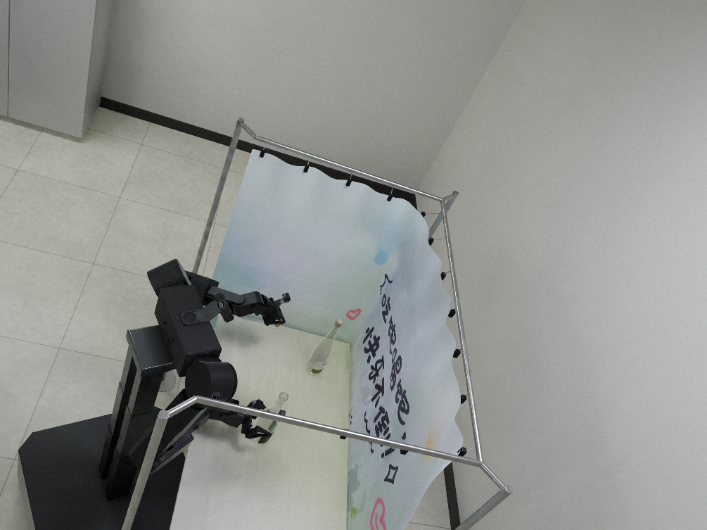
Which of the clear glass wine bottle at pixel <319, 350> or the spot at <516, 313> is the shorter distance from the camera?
the clear glass wine bottle at pixel <319, 350>
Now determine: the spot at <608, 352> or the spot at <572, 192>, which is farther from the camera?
the spot at <572, 192>
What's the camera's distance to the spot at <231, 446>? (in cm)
229 cm
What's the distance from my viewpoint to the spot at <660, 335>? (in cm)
225 cm
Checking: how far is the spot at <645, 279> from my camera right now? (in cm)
240 cm
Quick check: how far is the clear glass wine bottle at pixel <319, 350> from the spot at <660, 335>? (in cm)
127 cm
